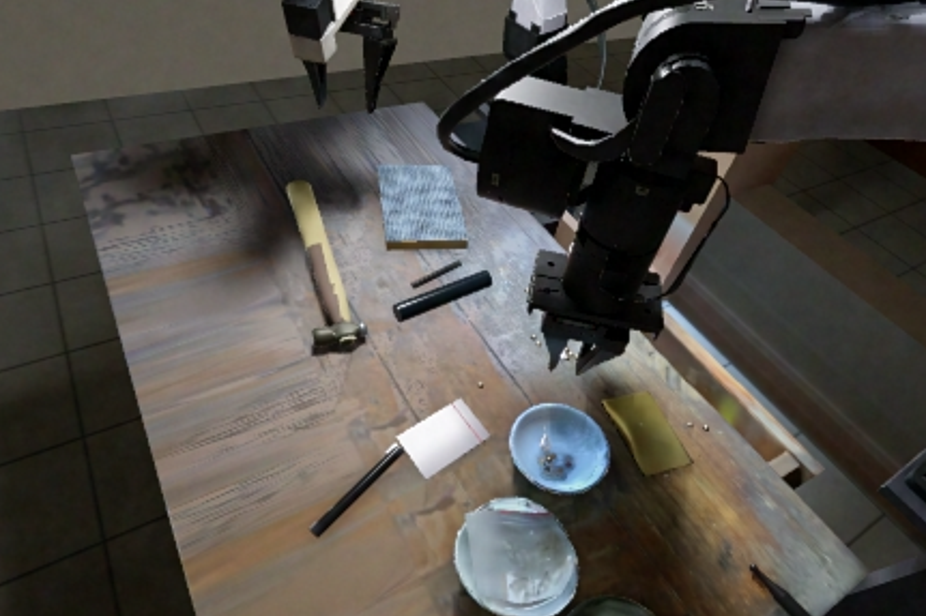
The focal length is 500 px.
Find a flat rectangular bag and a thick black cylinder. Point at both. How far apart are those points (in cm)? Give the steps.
Flat rectangular bag: at (435, 453), depth ≈ 45.8 cm
Thick black cylinder: at (428, 299), depth ≈ 54.6 cm
Difference across the image ≈ 15.6 cm
Depth difference = 54.6 − 45.8 = 8.8 cm
Total distance = √(difference across the image² + depth difference²) = √(15.6² + 8.8²) = 17.9 cm
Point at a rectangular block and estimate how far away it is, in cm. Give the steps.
Location: (424, 200)
Opposite edges: (382, 208), (459, 205)
Size in pixels = √((459 − 382)² + (208 − 205)²) = 77 px
Actual size ≈ 9.9 cm
Depth = focal length × actual size / size in pixels = 500 × 9.9 / 77 = 64.3 cm
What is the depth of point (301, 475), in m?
0.432
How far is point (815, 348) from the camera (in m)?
1.380
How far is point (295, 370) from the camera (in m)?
0.494
